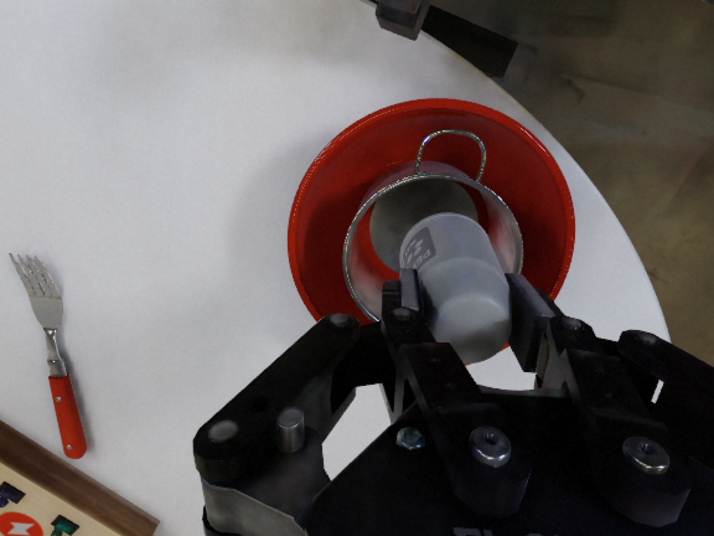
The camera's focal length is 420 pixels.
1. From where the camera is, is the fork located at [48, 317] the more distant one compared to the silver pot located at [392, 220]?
yes
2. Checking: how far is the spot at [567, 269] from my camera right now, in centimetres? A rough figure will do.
24
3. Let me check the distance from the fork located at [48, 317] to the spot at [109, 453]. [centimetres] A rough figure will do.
14
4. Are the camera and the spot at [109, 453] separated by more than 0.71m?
no
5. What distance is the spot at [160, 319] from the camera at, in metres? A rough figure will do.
0.33
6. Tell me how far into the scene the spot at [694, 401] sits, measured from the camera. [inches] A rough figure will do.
4
